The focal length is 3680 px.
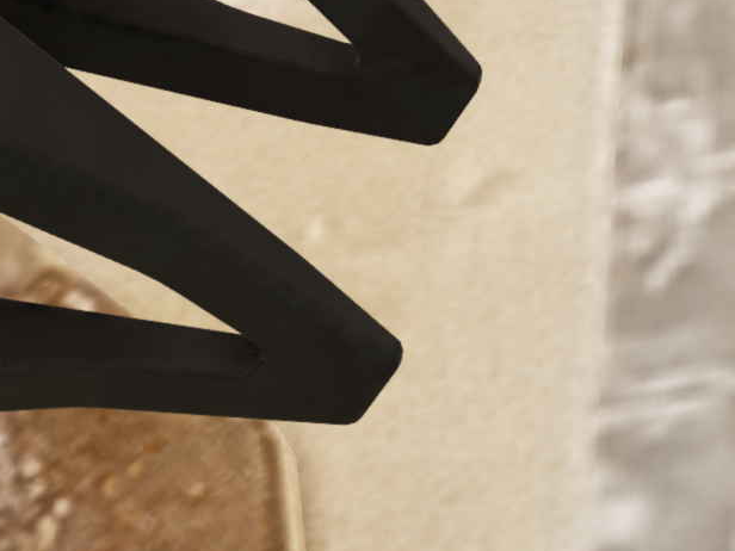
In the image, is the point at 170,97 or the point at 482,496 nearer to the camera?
the point at 482,496

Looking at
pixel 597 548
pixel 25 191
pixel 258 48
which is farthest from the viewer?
pixel 597 548

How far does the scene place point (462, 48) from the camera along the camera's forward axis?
461mm

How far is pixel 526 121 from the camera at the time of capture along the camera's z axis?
583 mm

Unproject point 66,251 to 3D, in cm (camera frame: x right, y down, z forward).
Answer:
(-4.9, -0.4, 59.8)

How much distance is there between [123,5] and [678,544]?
0.108 m

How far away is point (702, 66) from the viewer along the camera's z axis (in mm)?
577

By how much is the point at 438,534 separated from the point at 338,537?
1.6 centimetres

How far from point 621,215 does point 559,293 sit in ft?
0.057

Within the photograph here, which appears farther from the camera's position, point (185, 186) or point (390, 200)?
point (390, 200)

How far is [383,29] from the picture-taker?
459 millimetres

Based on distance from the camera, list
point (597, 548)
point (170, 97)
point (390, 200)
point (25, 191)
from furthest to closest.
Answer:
point (170, 97) > point (390, 200) > point (597, 548) > point (25, 191)

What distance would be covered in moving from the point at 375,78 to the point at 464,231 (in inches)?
4.14

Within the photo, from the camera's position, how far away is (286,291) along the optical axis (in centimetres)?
42.0

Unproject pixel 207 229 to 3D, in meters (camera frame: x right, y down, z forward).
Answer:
(-0.018, -0.005, 0.413)

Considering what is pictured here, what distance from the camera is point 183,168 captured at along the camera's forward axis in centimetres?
41.4

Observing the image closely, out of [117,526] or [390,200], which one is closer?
[117,526]

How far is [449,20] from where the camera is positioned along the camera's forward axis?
0.608 metres

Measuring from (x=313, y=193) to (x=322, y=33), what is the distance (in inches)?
1.61

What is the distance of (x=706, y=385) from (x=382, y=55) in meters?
0.090

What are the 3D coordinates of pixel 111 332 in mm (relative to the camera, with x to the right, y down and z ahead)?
(-30, 7, 434)

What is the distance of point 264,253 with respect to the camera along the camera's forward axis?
0.419 meters

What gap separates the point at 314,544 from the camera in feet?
1.735
